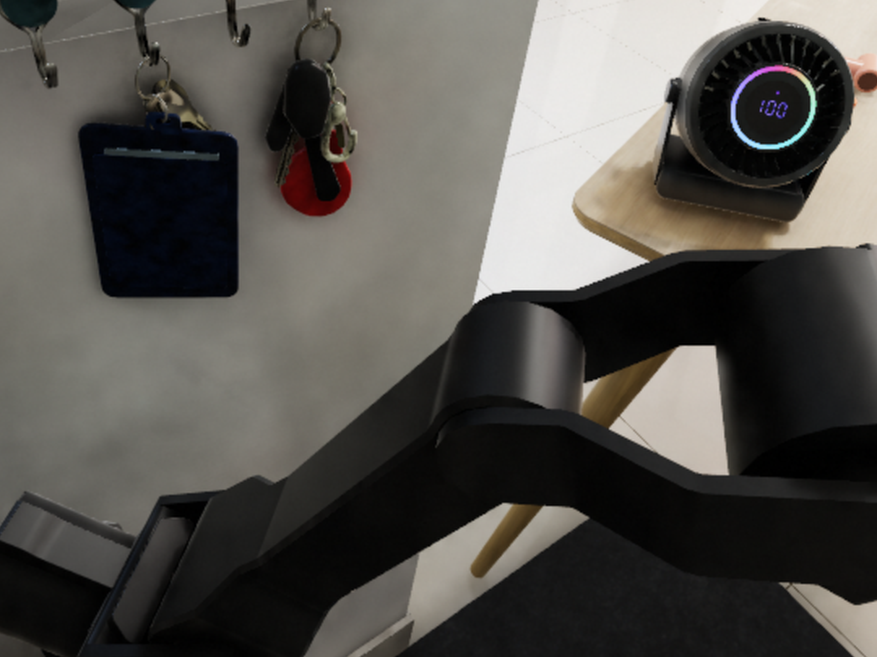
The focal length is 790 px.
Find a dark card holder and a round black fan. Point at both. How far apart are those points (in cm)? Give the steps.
Dark card holder: pixel (138, 182), depth ≈ 39.1 cm
Round black fan: pixel (773, 83), depth ≈ 71.4 cm
Offset in the image plane ≈ 46.3 cm
Depth offset = 71.4 − 39.1 = 32.3 cm
Straight-line distance = √(offset in the image plane² + depth offset²) = √(46.3² + 32.3²) = 56.5 cm
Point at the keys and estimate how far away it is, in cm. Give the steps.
Pixel: (328, 179)
Edge pixels: (267, 125), (345, 113)
Size in pixels = √((345 − 267)² + (125 − 113)²) = 79 px
Physical size ≈ 4.3 cm
Depth = focal length × physical size ÷ size in pixels = 790 × 4.3 ÷ 79 = 43.0 cm
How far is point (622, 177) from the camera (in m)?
0.83
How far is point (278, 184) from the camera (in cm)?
45.7
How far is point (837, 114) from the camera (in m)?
0.72
